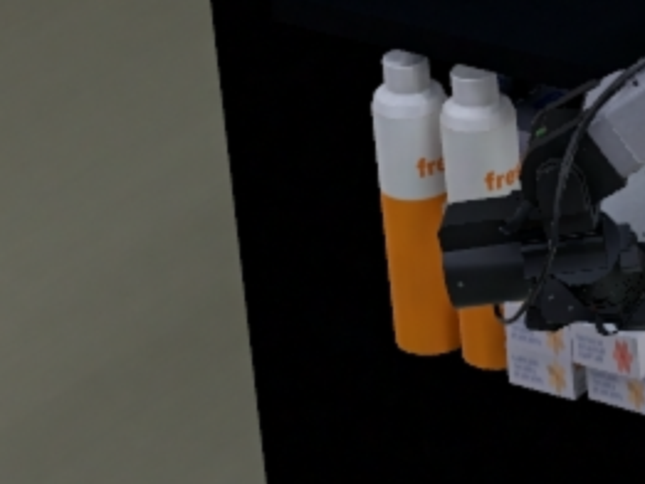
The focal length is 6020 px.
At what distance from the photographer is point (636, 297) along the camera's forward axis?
13.930 feet

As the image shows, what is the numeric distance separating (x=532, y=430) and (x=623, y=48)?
1.988 feet

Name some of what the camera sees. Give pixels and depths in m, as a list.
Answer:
- soap box (527, 361): 4.509 m

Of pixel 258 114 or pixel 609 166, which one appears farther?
pixel 258 114

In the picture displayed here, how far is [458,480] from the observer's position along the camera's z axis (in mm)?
4856

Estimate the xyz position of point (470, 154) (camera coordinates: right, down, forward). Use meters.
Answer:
(0.110, -0.065, 4.469)

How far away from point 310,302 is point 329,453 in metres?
0.136

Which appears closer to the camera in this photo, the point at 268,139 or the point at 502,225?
the point at 502,225

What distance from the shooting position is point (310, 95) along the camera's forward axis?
4609 millimetres

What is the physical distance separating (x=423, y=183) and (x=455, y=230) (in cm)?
33.3

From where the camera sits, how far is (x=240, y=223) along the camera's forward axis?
4666 millimetres

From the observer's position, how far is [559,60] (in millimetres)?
4384

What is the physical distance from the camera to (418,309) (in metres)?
4.565

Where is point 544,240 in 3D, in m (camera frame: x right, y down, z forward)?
(0.154, -0.001, 4.176)

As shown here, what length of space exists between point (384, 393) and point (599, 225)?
63.3 cm

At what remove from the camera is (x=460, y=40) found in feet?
14.557

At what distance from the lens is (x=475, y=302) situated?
420.3 cm
